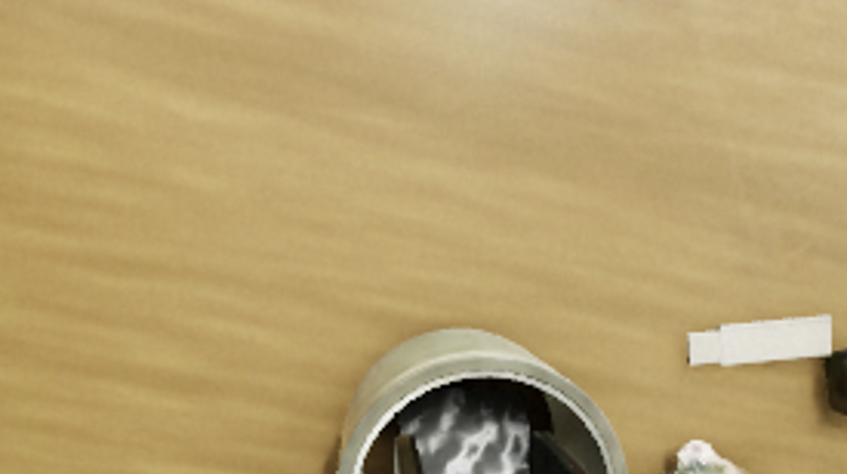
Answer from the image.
What is the distance that the fingertips are from the memory stick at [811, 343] in cm? A rough figure will do. Reply in plain English. -> The memory stick is 14 cm away.
